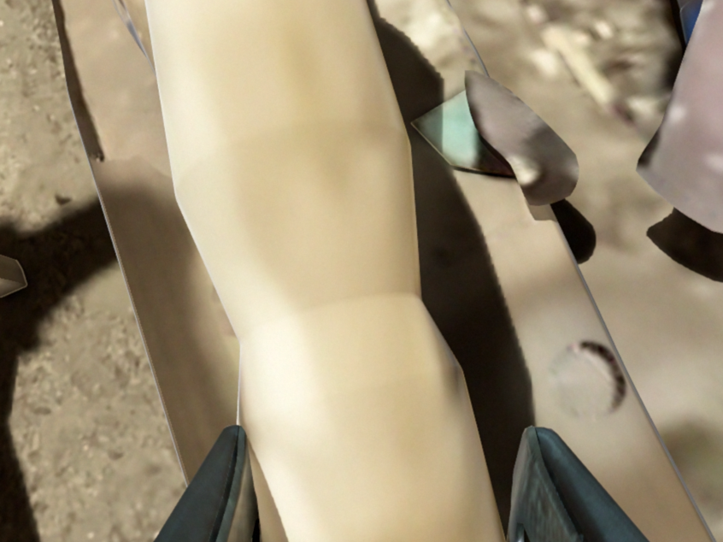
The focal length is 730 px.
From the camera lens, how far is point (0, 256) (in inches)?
27.37

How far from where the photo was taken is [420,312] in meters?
0.101

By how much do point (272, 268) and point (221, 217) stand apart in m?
0.011

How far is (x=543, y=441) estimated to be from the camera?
0.097 m

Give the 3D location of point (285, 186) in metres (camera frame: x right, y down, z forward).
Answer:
(-0.010, -0.011, 0.096)

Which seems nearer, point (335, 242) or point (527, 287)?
point (335, 242)

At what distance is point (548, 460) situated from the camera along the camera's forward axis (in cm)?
9.3

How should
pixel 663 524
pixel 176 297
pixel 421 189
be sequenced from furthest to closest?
pixel 176 297
pixel 421 189
pixel 663 524

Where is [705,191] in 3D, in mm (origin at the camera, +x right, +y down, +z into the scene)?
(90, -21, 193)

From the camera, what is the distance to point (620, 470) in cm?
18.6

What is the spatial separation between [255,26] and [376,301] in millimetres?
42

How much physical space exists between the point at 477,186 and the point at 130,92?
0.886 feet

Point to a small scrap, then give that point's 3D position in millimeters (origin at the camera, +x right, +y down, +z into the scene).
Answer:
(498, 128), at (38, -39, 202)

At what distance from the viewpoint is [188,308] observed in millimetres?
372

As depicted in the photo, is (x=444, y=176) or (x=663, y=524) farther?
(x=444, y=176)

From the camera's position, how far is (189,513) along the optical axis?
3.17 inches

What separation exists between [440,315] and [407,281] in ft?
0.322

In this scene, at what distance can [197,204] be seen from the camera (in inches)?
4.03
